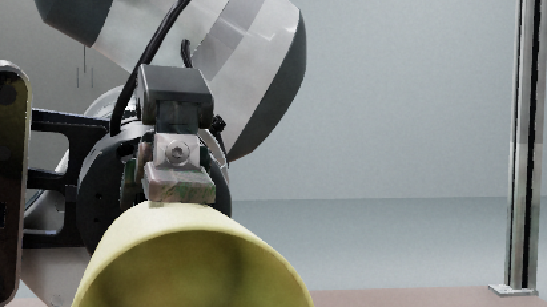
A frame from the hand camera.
Input: Guess how far pixel <45, 265> is from the lens. [inches] Leave out the unit.
Output: 19
Input: Which is at less depth: pixel <128, 153> or pixel <137, 185>?
Output: pixel <137, 185>
Input: For this image, determine the depth of pixel <518, 302>. [inches] Leave out the unit.
Output: 58
